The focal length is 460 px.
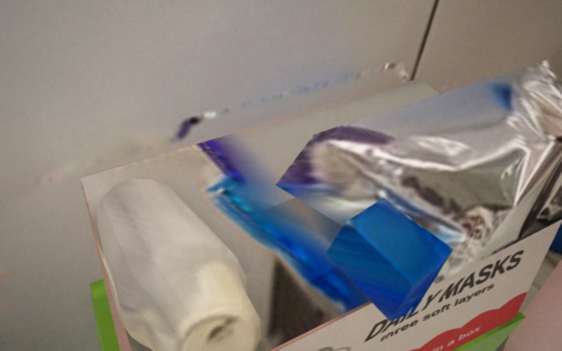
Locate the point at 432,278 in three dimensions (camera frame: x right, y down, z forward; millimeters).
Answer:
(48, 32, 145)

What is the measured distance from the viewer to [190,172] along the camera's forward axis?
7.63 inches

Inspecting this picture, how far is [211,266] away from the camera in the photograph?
5.15 inches

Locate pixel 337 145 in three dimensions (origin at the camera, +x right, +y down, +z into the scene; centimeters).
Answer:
(1.9, -1.0, 15.7)

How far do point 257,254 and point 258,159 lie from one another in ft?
0.180

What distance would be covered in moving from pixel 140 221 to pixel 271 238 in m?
0.046

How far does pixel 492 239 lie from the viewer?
0.165 metres

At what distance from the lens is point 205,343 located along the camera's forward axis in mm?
118

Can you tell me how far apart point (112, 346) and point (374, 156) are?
0.167 meters

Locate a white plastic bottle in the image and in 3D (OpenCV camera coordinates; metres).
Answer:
(157, 235), at (-0.037, 0.018, 0.138)

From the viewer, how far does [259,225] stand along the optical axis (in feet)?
0.562

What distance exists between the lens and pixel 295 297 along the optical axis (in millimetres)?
149

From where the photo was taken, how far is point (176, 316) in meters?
0.117

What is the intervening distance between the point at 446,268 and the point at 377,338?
0.052m

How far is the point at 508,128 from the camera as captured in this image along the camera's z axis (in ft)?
0.556

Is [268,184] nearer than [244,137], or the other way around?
[268,184]

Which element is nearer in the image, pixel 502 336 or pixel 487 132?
pixel 487 132

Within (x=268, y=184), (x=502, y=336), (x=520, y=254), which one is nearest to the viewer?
(x=268, y=184)
